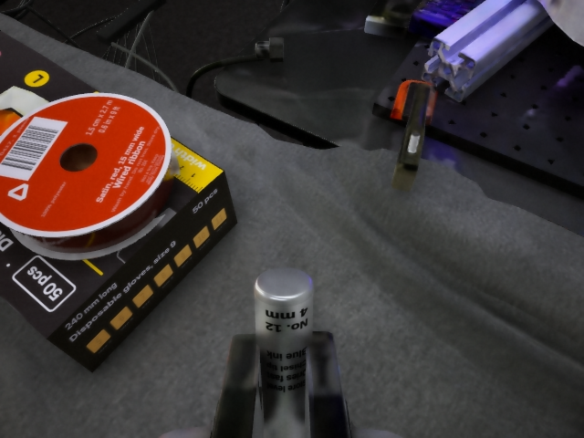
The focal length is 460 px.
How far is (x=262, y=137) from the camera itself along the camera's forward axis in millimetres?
368

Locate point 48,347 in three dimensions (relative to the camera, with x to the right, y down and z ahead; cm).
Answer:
(-14.6, 7.7, 27.8)

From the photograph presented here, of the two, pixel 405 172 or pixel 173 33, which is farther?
pixel 173 33

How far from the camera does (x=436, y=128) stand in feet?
1.175

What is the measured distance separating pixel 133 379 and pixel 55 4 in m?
1.833

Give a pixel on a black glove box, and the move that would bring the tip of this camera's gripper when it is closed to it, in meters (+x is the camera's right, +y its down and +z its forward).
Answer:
[83,315], offset (-0.105, 0.014, 0.127)

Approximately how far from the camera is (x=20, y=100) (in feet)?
0.994

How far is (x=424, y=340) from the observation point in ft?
0.926

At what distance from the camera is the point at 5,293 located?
235 millimetres

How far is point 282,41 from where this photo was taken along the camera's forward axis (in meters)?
0.392

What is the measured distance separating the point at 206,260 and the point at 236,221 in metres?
0.035

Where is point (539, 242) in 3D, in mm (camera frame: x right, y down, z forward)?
(159, 15, 297)

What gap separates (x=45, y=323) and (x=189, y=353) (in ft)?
0.270

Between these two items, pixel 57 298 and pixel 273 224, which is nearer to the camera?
pixel 57 298

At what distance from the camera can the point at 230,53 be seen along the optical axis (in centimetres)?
153.5

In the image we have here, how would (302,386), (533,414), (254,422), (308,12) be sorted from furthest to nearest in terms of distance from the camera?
(308,12) → (533,414) → (302,386) → (254,422)

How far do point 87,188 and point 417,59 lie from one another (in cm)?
29.6

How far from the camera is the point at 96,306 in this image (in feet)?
0.795

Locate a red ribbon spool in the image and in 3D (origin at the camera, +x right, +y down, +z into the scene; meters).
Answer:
[120, 151], at (-0.094, -0.037, 0.253)
